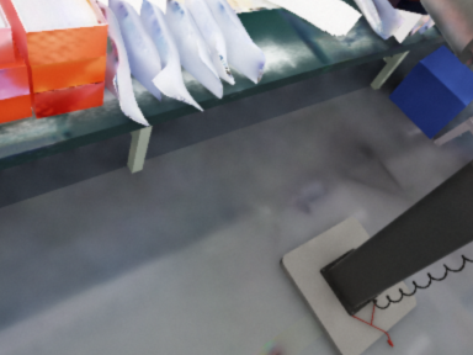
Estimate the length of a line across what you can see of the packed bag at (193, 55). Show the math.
Real size: about 18.7 cm
Opposite edges: (174, 0), (205, 87)
Size in pixels = sqrt((205 - 174)^2 + (87 - 0)^2) = 92 px
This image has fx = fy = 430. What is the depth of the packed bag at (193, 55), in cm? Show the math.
Depth = focal length * real size / size in pixels = 430 * 18.7 / 92 = 87.4 cm
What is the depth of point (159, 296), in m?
1.378
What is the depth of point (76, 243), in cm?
137.8
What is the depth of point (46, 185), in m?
1.446
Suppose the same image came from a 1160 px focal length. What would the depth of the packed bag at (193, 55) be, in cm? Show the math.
Depth = focal length * real size / size in pixels = 1160 * 18.7 / 92 = 235.8 cm
